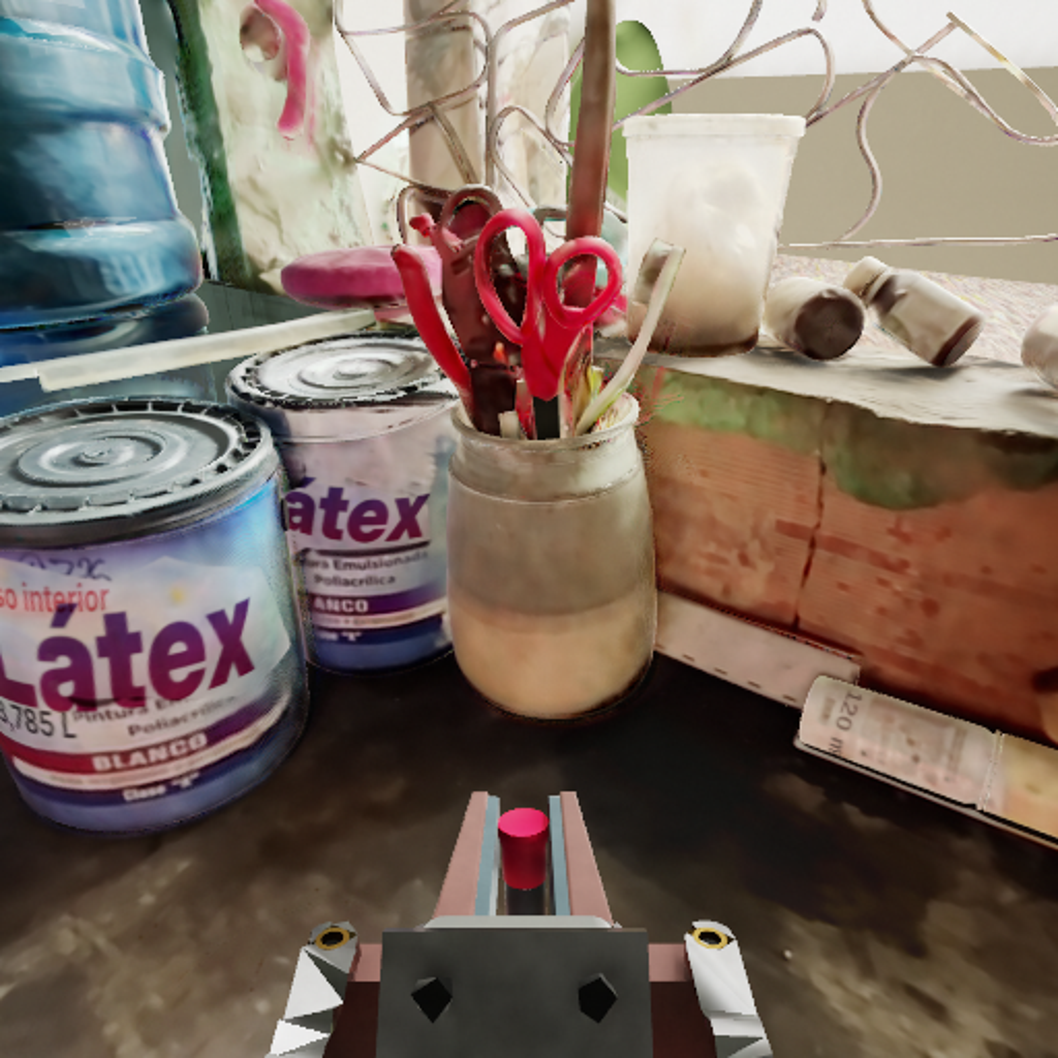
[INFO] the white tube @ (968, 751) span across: 4.2 centimetres
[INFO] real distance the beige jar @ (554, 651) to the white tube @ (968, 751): 22.8 centimetres
